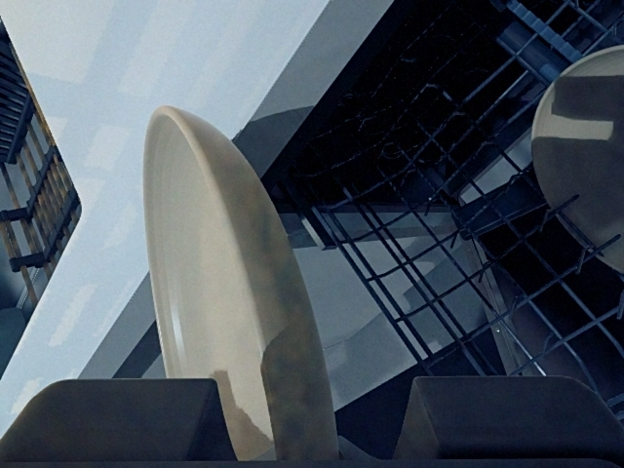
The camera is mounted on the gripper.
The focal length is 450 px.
Relative to the gripper's current aim, how far over and up or down is the dishwasher rack at pixel [535, 53]?
Options: right 0.219 meters; down 0.103 meters | right 0.219 meters; up 0.103 meters | left 0.219 meters; up 0.103 meters | left 0.219 meters; down 0.103 meters
right 0.219 meters; up 0.103 meters
Advance the TCP 0.7 meters along its approach direction: would it remain short of the dishwasher rack at pixel [535, 53]?
Options: Yes | No
No
